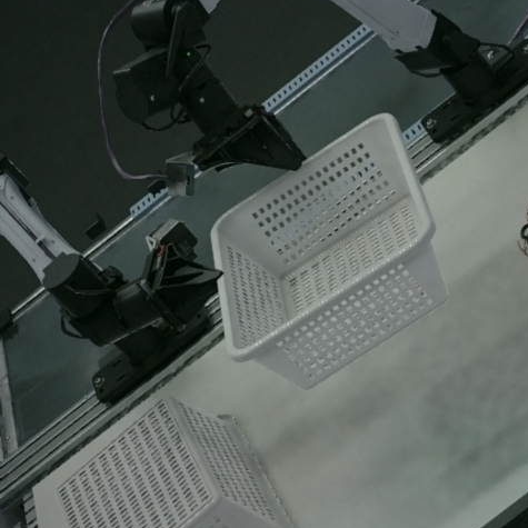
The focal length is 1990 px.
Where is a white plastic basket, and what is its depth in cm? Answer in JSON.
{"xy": [248, 231], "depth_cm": 248.4}
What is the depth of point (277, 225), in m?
2.482
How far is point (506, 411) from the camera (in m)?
2.310
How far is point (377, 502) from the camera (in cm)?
233.2
